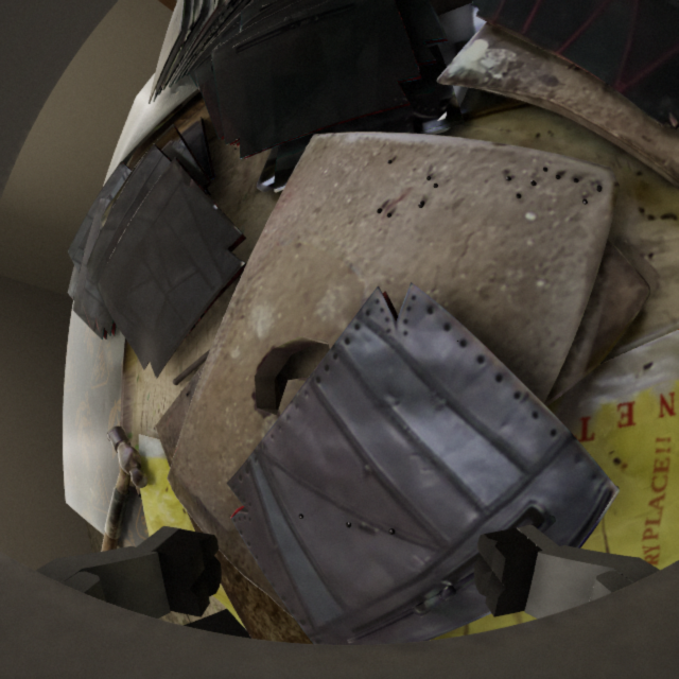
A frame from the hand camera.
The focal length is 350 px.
How far off is the spot at (515, 402) from the fingertips in each gripper direction in cm? Use a full sentence. Answer: I can touch the spot at (515, 402) with my fingertips by moving 7.1 centimetres to the right, 3.6 centimetres up and 5.5 centimetres forward.
How far off is the spot at (142, 330) from the fingertips in each gripper direction in cm? Use a full sentence. Answer: I can touch the spot at (142, 330) with my fingertips by moving 23.4 centimetres to the left, 9.4 centimetres up and 26.8 centimetres forward.
How far off is the spot at (476, 281) from the fingertips in each gripper direction in cm? Use a full sentence. Answer: I can touch the spot at (476, 281) with my fingertips by moving 7.1 centimetres to the right, 9.9 centimetres up and 9.5 centimetres forward.
For alignment with the hammer at (133, 457), would you move the gripper left or right? Tell me briefly. Answer: Measured against the claw, the hammer at (133, 457) lies left.
Is the hammer at (133, 457) beyond where the jaws end up after a 10 centimetres advance along their pointing direction? Yes or no? Answer: Yes.
